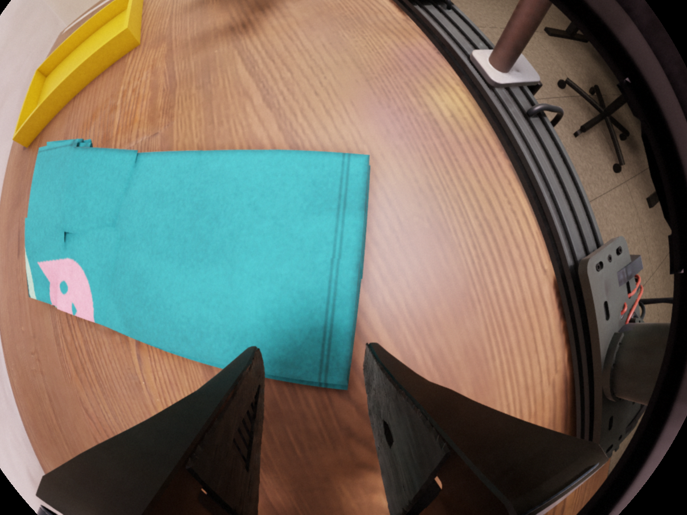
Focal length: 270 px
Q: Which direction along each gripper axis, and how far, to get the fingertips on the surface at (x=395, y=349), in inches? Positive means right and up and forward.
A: 2.2, -2.3, 2.6
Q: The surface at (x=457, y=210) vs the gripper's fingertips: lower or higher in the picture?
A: higher
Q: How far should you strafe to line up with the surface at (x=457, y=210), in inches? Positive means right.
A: 4.3
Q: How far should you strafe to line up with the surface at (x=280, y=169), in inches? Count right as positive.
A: -0.8
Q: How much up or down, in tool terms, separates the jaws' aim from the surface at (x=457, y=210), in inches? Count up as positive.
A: 1.2
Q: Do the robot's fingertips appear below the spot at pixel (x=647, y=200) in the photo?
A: yes
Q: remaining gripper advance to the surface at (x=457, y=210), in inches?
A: 4.3
